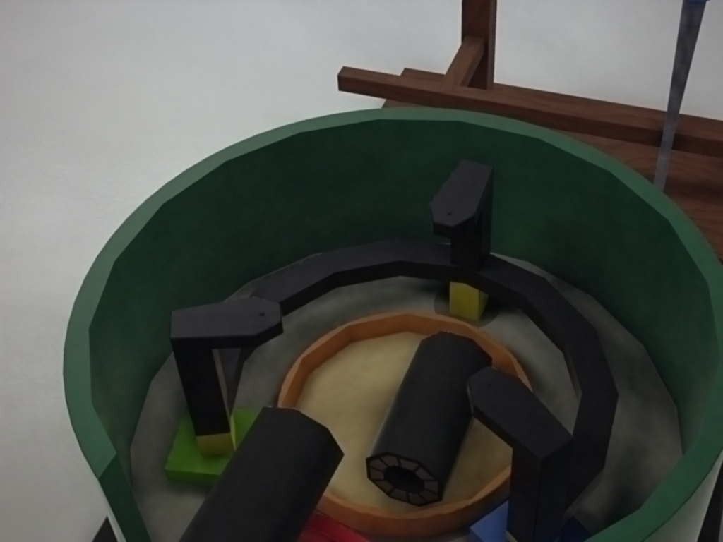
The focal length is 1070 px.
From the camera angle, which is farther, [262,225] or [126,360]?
[262,225]

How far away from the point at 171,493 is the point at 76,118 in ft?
0.90

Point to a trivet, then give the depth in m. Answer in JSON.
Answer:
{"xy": [222, 336], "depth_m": 0.274}

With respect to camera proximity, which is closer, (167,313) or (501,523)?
(501,523)

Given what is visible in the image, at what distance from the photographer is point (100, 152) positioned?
510 millimetres

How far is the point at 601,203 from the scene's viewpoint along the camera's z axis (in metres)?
0.33

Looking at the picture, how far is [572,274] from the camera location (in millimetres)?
356

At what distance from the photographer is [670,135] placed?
39.6 centimetres

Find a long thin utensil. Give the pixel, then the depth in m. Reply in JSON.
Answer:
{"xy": [688, 18], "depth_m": 0.365}

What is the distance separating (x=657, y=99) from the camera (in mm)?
517

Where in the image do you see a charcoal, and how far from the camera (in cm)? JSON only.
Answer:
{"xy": [305, 462], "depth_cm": 23.9}

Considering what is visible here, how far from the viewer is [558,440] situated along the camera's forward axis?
24.6 centimetres

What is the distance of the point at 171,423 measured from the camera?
0.33m

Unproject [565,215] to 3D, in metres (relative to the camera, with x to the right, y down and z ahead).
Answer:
(0.065, -0.018, 0.342)

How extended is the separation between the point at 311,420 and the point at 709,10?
416mm

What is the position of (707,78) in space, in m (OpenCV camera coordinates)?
(0.170, -0.094, 0.526)

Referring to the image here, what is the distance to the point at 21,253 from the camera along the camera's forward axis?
46.3 cm

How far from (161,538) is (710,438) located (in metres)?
0.15

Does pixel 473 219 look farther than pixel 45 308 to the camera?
No

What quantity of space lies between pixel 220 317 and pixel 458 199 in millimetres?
77
